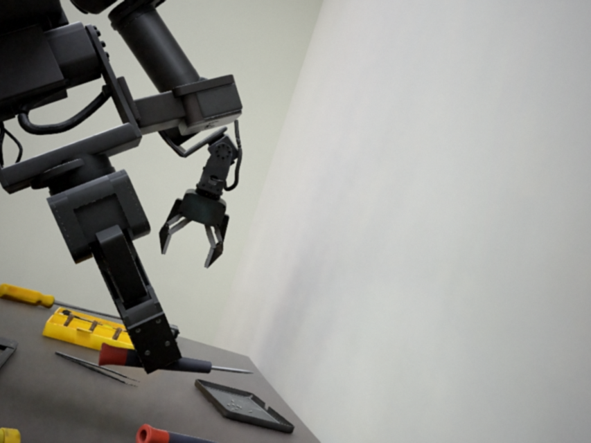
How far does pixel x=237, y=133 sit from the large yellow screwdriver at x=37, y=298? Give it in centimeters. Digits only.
42.5
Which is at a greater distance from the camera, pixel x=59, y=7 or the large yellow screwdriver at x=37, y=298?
large yellow screwdriver at x=37, y=298
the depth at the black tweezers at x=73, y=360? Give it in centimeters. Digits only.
74.1
